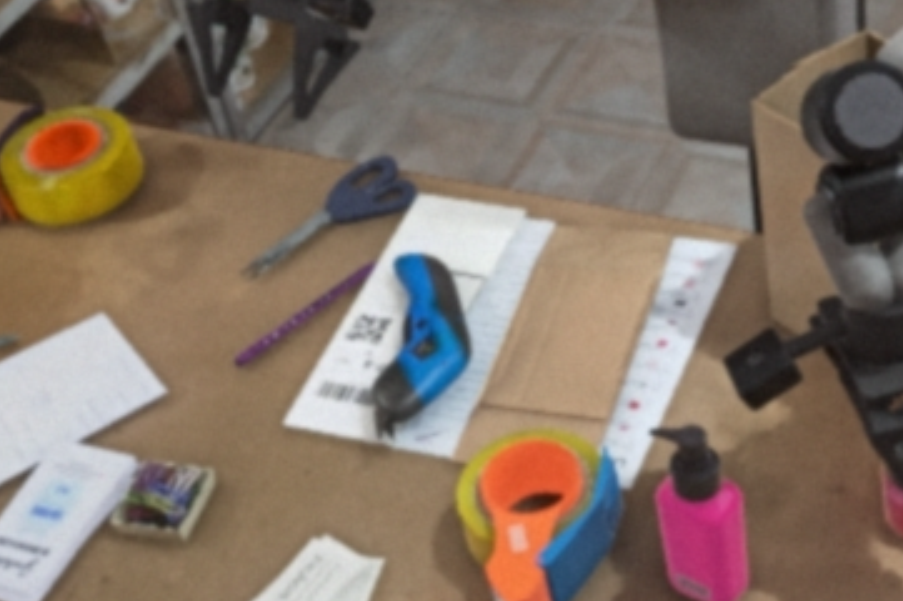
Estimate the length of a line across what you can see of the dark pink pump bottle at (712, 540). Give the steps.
Physical size ≈ 5.7 cm
Endpoints: (665, 544), (745, 538)
Size in the image = sqrt((745 - 665)^2 + (544 - 538)^2) = 80 px
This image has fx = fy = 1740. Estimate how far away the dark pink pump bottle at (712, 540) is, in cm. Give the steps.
Depth = focal length * physical size / size in the image = 1740 * 5.7 / 80 = 124.0 cm
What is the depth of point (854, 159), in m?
1.072
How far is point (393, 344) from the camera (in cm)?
149.8
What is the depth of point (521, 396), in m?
1.427
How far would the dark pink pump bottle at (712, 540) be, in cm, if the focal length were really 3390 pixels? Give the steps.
Depth = focal length * physical size / size in the image = 3390 * 5.7 / 80 = 241.5 cm
